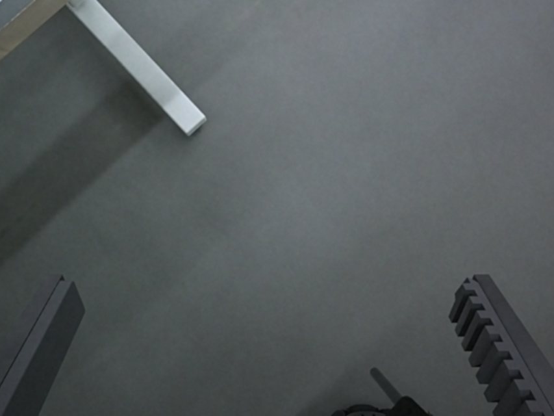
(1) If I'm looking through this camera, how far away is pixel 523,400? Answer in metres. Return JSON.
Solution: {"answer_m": 0.075}
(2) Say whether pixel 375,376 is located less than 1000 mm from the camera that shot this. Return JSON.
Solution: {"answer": true}
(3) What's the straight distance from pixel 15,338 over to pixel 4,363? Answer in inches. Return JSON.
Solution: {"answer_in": 0.2}
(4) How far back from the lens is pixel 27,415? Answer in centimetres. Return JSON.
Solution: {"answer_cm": 7.5}
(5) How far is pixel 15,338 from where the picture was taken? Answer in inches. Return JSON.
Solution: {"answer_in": 3.1}
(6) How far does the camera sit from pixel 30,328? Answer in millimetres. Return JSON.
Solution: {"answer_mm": 81}
